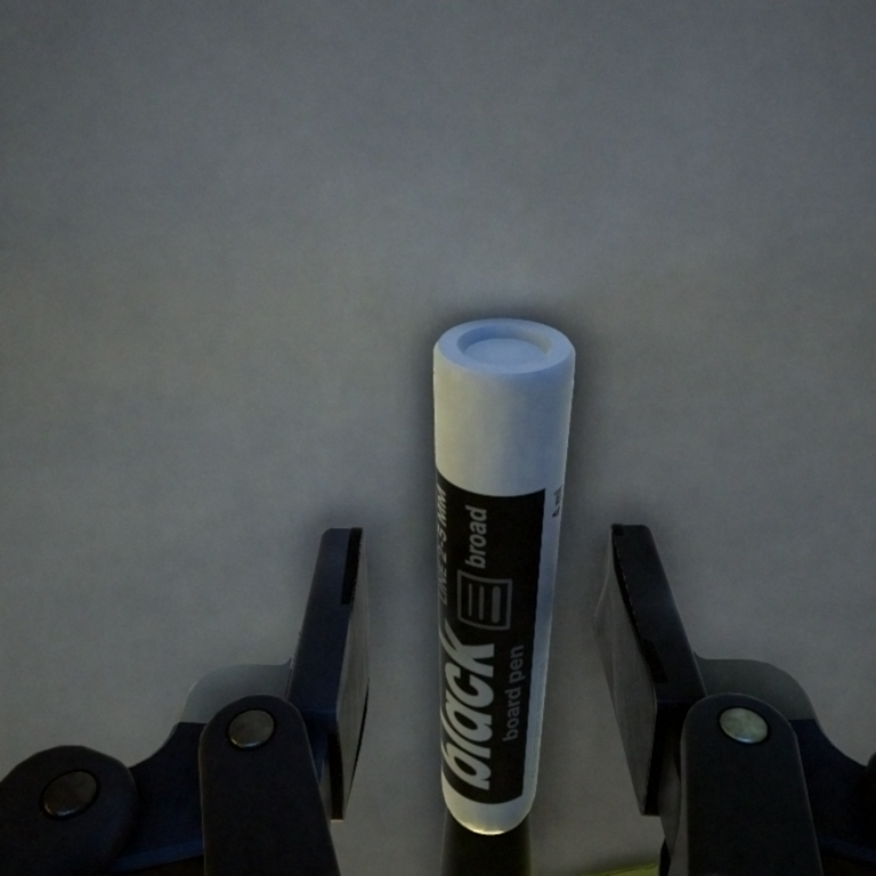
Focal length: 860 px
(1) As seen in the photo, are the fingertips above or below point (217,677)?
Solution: above
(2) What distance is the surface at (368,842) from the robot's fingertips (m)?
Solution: 0.080
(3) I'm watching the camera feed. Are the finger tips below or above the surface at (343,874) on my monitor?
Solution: above
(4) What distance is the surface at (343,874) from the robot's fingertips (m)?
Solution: 0.093
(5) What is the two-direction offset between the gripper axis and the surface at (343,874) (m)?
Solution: 0.028 left, 0.088 down
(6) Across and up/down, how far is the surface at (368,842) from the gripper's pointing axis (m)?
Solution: 0.022 left, 0.077 down
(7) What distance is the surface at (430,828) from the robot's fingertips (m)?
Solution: 0.073
